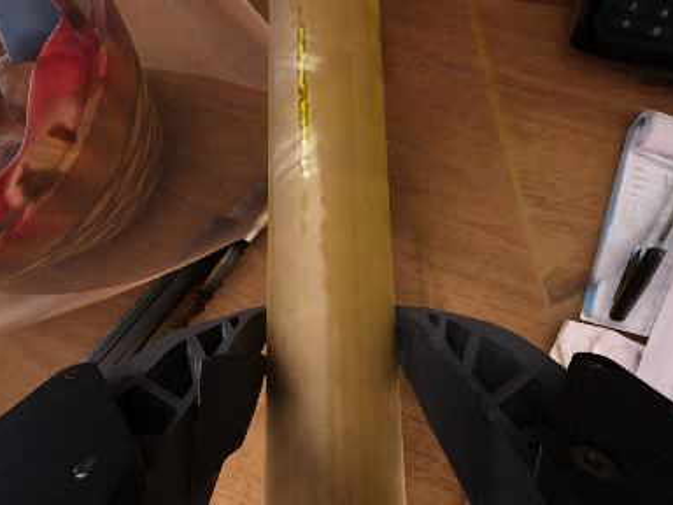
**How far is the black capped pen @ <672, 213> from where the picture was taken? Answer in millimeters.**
162 millimetres.

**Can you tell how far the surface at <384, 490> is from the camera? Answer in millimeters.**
87 millimetres.

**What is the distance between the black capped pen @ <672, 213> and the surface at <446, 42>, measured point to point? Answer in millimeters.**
152 millimetres.

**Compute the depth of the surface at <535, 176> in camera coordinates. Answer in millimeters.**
184 millimetres.

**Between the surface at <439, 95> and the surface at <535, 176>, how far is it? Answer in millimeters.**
73 millimetres.

